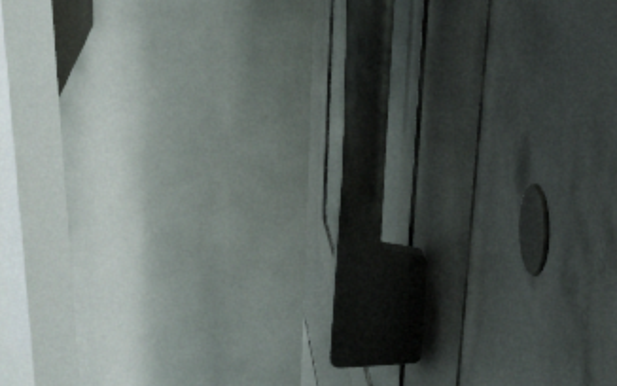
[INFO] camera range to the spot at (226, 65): 29.6 inches
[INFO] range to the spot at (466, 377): 8.1 inches
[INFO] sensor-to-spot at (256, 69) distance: 29.7 inches
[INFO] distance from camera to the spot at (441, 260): 8.7 inches
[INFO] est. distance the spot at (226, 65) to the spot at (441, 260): 21.5 inches
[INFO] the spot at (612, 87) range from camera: 5.1 inches
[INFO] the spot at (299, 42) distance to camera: 29.6 inches
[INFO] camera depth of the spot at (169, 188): 30.6 inches
